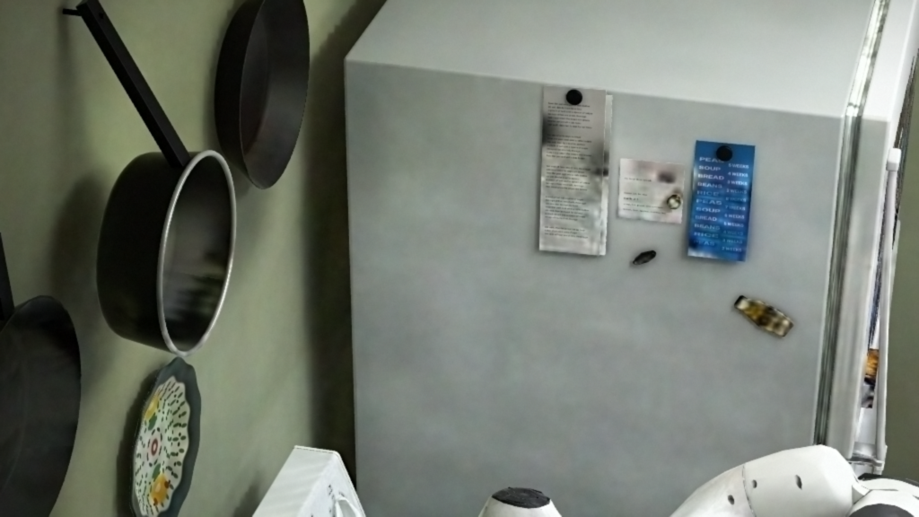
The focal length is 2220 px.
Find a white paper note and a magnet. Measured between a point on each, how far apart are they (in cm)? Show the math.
White paper note: at (568, 171), depth ≈ 300.1 cm
Magnet: at (779, 320), depth ≈ 303.1 cm
Gap in the image plane ≈ 35.3 cm
Depth gap = 303.1 − 300.1 = 3.0 cm
Total distance = √(gap in the image plane² + depth gap²) = √(35.3² + 3.0²) = 35.4 cm
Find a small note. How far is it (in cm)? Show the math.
Location: (664, 182)
Edge pixels: (619, 187), (682, 193)
Size in the image = √((682 − 619)² + (193 − 187)²) = 63 px
Actual size ≈ 8.6 cm
Depth = focal length × actual size / size in the image = 2220 × 8.6 / 63 = 303.0 cm
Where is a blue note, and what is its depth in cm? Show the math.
Location: (724, 188)
Edge pixels: (691, 198), (750, 203)
Size in the image = √((750 − 691)² + (203 − 198)²) = 59 px
Actual size ≈ 7.8 cm
Depth = focal length × actual size / size in the image = 2220 × 7.8 / 59 = 293.5 cm
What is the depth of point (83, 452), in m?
2.494
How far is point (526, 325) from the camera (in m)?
3.148
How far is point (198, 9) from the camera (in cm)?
265.7
